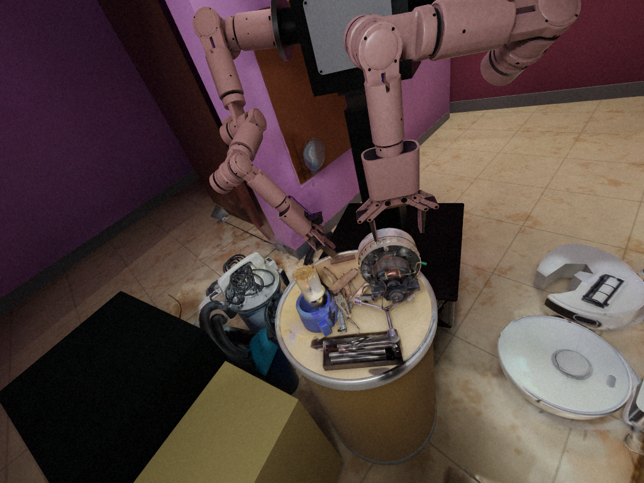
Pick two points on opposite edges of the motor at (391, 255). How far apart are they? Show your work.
Real span ≈ 17.0 cm
Edges: (391, 228), (393, 301)
Span in pixels = √((393 − 391)² + (301 − 228)²) = 73 px
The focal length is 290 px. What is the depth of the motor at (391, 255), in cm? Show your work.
Distance from the camera = focal length × real span ÷ span in pixels = 290 × 17.0 ÷ 73 = 67.5 cm
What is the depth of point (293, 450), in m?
0.66
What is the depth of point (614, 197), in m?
1.54
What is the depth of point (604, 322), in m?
1.03
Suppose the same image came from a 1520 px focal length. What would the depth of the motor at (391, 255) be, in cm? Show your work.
Distance from the camera = focal length × real span ÷ span in pixels = 1520 × 17.0 ÷ 73 = 354.0 cm
